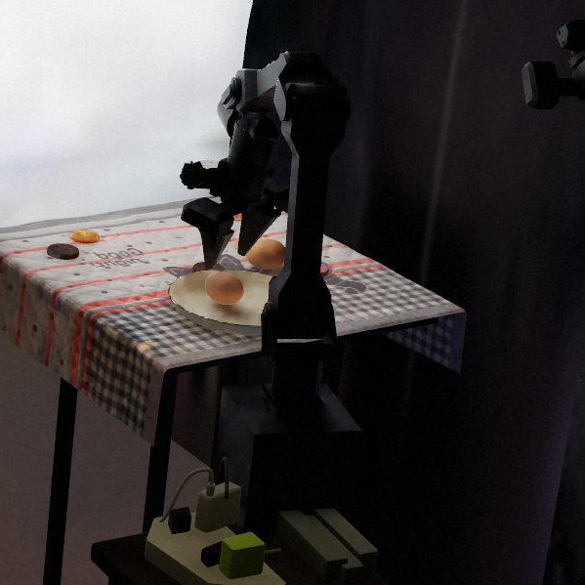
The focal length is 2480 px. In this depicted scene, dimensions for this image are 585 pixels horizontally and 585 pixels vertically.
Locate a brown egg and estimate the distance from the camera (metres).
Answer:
[220, 290], 3.371 metres

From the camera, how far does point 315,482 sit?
309.6cm

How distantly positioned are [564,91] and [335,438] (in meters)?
0.646

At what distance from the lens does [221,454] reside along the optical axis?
3.173 metres

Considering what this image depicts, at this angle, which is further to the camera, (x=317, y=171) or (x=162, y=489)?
(x=162, y=489)

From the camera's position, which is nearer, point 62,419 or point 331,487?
point 331,487

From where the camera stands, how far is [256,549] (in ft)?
9.586

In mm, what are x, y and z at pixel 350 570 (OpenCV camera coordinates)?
(70, 336, 2997)

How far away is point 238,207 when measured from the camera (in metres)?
3.318

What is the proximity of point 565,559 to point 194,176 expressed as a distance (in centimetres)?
72.3

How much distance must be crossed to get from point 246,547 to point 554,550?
0.645m

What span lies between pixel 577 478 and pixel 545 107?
50.8 centimetres

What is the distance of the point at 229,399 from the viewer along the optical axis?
3.138m

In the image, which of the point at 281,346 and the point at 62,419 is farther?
the point at 62,419

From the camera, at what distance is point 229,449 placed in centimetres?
313.8

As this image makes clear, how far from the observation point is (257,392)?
10.359ft

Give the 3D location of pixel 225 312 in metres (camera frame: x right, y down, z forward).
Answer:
(-0.092, 0.027, 3.373)

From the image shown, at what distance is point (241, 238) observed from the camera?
3.405 m
